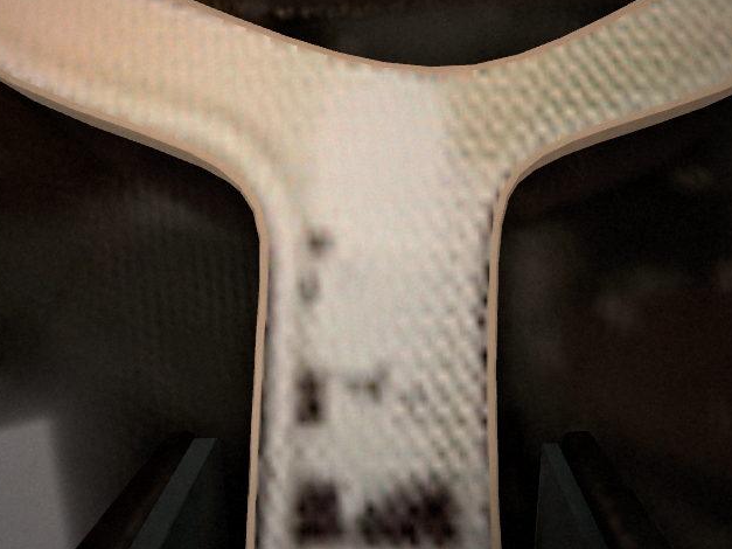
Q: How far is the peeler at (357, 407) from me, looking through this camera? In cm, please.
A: approx. 7.2 centimeters
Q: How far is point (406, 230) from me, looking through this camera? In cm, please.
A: approx. 7.5 centimeters
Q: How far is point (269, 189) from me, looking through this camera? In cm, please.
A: approx. 7.7 centimeters
